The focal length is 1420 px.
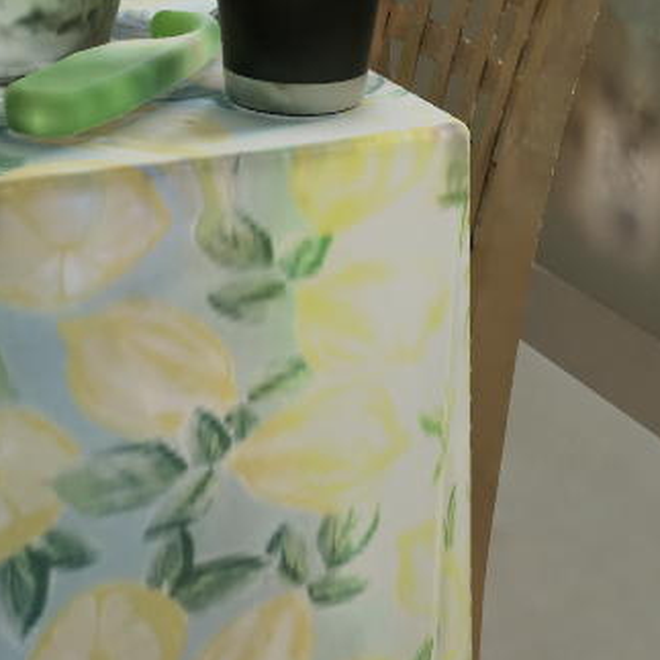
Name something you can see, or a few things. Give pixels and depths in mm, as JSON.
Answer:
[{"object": "green utensil", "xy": [64, 99], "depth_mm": 605}]

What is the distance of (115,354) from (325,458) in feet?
0.42

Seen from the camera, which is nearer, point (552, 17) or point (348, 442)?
point (348, 442)

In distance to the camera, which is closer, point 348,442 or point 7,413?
point 7,413

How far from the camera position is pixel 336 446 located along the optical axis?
27.21 inches

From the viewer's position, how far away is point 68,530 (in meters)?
0.65

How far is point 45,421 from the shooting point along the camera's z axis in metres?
0.62

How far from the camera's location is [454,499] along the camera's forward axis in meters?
0.74

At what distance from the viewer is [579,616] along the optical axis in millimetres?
1568

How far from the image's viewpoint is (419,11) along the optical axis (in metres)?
1.09

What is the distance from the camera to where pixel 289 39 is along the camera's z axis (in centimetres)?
63.4

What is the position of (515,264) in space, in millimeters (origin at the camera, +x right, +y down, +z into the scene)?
(125, -44, 948)

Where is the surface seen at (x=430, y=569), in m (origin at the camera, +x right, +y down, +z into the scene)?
(0.053, 0.124, 0.751)

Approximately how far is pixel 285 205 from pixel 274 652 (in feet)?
0.79

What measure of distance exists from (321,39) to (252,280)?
0.372 feet

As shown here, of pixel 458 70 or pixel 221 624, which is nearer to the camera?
pixel 221 624

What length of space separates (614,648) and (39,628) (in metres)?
0.98

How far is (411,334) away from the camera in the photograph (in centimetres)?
68.5
